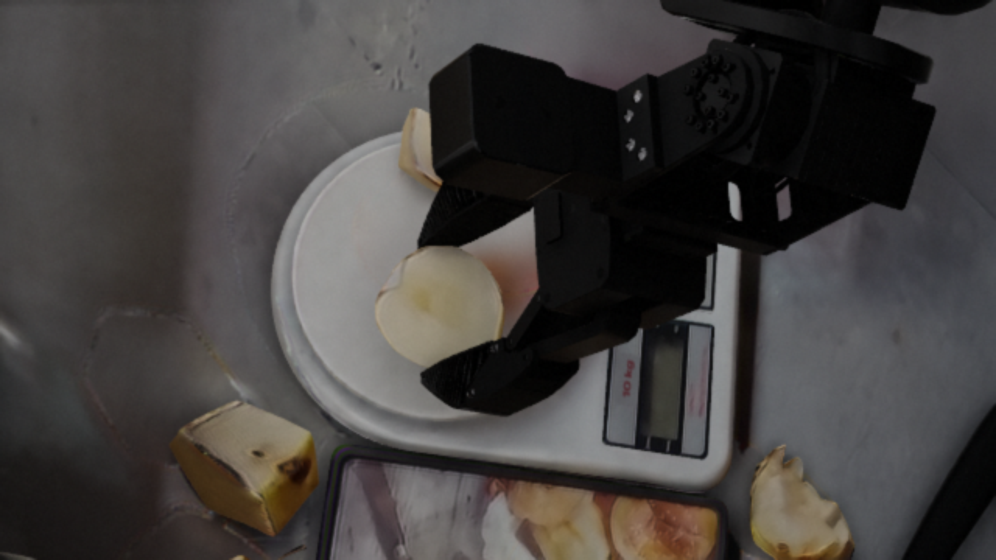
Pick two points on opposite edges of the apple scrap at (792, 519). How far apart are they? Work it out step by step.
Real size ≈ 4.2 cm
Edges: (759, 546), (820, 497)
Apparent size = √((820 − 759)² + (546 − 497)²) = 78 px
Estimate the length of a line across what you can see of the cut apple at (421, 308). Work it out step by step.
Real size ≈ 6.0 cm
Edges: (378, 326), (494, 279)
Apparent size = √((494 − 378)² + (326 − 279)²) = 125 px
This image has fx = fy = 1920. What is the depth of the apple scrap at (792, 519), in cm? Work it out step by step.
Distance from the camera = focal length × real size ÷ apparent size = 1920 × 4.2 ÷ 78 = 103.4 cm
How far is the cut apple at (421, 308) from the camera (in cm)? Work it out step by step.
Distance from the camera = focal length × real size ÷ apparent size = 1920 × 6.0 ÷ 125 = 92.2 cm
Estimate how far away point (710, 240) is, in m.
0.781
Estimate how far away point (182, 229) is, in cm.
100.9
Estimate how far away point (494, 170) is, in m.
0.698
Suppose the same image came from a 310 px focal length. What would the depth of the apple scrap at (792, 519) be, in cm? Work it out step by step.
Distance from the camera = focal length × real size ÷ apparent size = 310 × 4.2 ÷ 78 = 16.7 cm
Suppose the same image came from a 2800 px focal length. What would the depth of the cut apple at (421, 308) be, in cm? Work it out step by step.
Distance from the camera = focal length × real size ÷ apparent size = 2800 × 6.0 ÷ 125 = 134.4 cm
